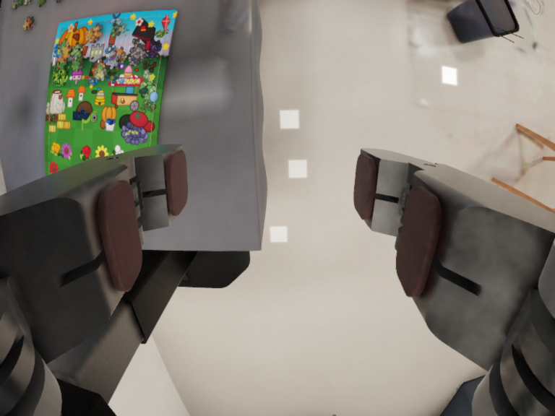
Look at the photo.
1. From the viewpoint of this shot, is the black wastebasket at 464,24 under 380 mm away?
no
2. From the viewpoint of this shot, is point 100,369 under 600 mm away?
yes
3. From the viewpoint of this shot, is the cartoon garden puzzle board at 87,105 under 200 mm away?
no
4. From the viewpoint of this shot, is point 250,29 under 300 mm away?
no
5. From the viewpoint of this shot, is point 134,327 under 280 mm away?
no
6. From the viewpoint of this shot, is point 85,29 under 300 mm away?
no
